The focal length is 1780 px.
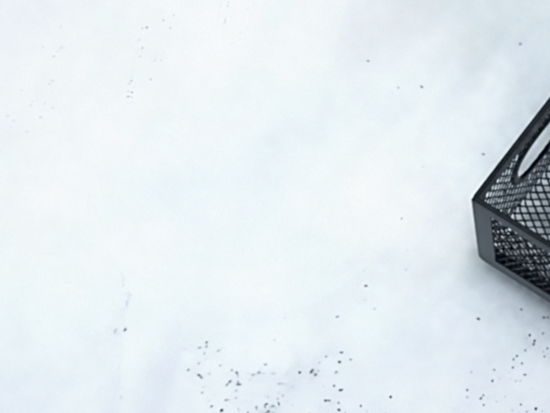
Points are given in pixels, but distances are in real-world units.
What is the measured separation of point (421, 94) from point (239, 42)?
93 mm

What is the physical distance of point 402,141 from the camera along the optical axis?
0.809 meters

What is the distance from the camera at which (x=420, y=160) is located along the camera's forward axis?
80.3 centimetres

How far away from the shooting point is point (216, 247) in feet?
2.636

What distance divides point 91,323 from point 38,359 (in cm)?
2.8

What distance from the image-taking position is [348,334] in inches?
30.53

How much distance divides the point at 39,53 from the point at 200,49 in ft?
0.258

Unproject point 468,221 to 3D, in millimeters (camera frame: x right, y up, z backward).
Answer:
(86, -7, -787)

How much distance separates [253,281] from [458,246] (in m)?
0.093

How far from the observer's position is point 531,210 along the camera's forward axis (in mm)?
784

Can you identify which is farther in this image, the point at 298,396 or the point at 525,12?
the point at 525,12

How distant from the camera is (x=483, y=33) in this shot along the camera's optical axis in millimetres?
824

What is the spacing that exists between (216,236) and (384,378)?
104mm

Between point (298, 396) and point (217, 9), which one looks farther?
point (217, 9)

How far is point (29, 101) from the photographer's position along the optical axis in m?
0.851

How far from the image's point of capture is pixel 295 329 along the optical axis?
781 mm

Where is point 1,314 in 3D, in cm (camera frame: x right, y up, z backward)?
(-12.3, -4.9, -80.9)

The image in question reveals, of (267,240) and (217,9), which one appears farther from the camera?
(217,9)

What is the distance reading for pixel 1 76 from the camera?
0.859 metres

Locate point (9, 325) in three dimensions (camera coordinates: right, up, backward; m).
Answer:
(-0.119, -0.053, -0.806)

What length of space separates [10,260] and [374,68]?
0.189 m
